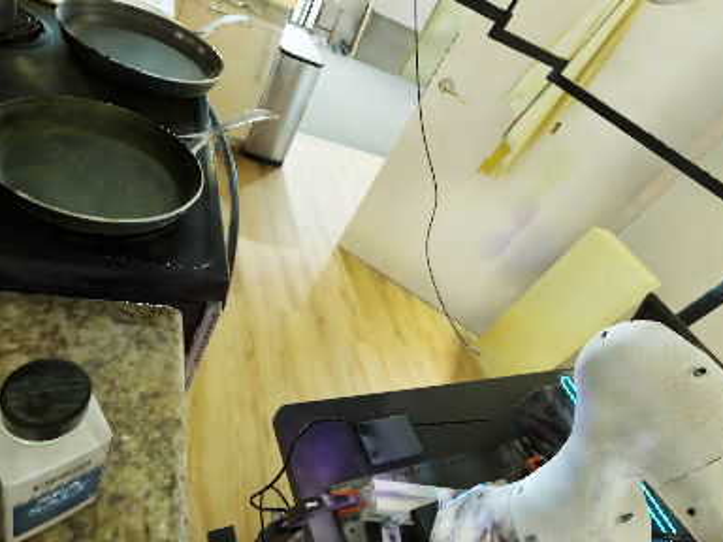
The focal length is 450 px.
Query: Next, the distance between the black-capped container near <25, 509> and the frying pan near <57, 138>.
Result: 51.3 cm
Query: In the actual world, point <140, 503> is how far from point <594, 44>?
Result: 197.0 cm
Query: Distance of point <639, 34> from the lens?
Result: 168.7 cm
